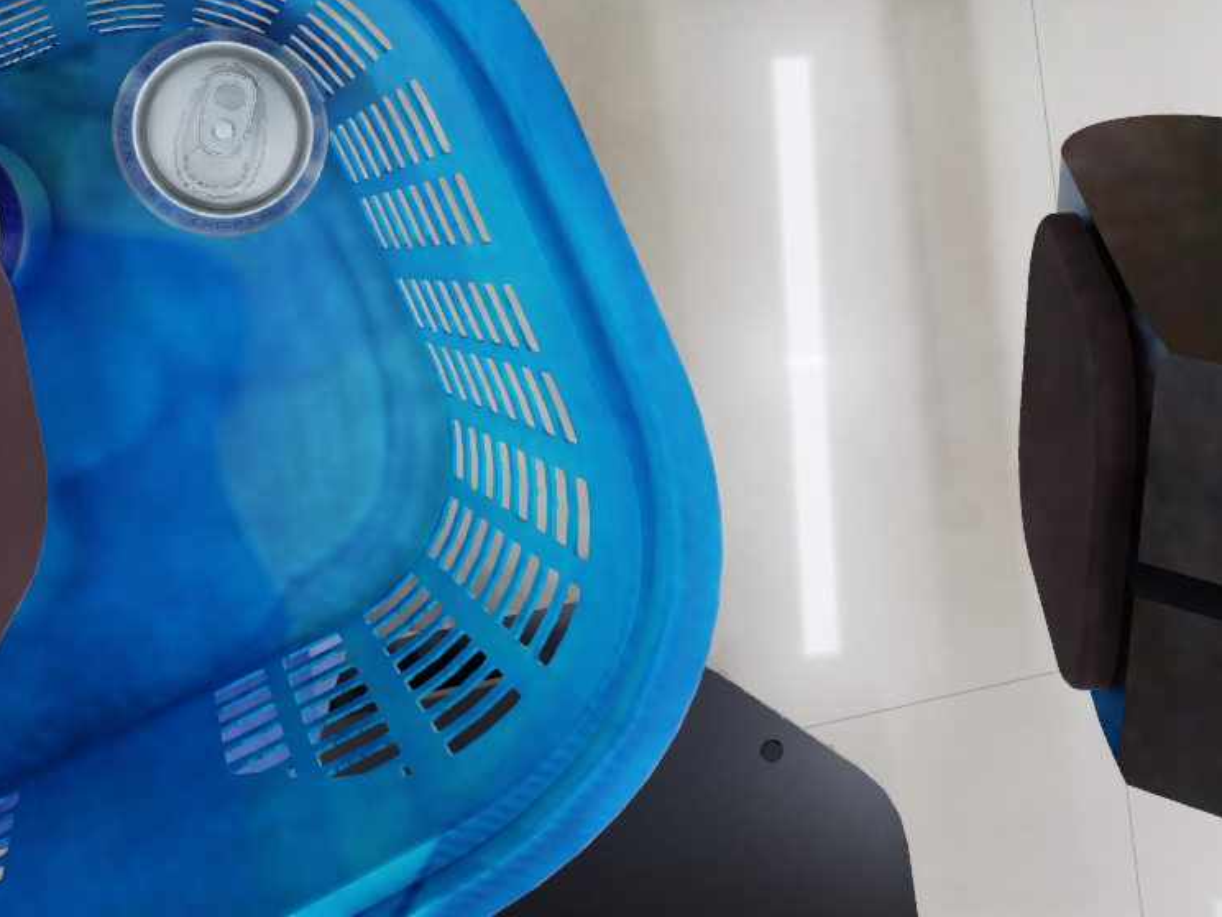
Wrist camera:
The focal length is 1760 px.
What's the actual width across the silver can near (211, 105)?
65 mm

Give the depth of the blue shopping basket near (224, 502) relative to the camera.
695 mm

